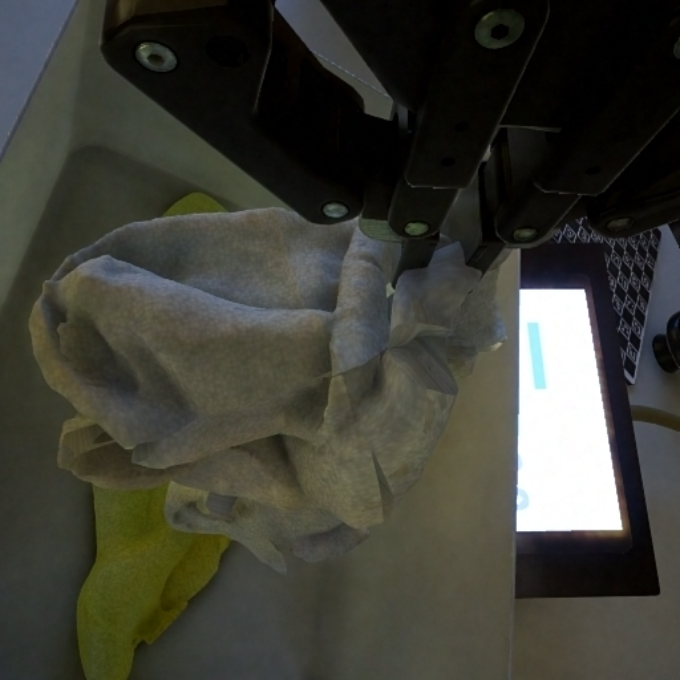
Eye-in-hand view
Judge whether the grey cloth located at 175,360 lies more than 0.07 m away from the camera. Write 1 for yes and 0 for no. Answer: 1
dist the grey cloth located at 175,360 to pixel 668,235? Answer: about 0.879 m
From where this photo was taken, how far away is pixel 286,44? Answer: about 0.104 m
Kindly provide the distance between pixel 663,438 and pixel 286,44. Answer: about 0.732 m
